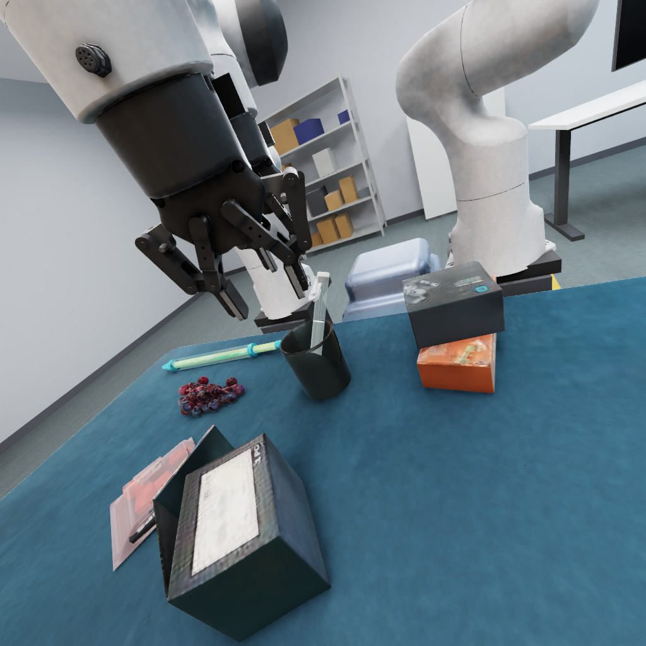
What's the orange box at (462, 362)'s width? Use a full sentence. The true width of the orange box at (462, 362) is 2.4 inches.
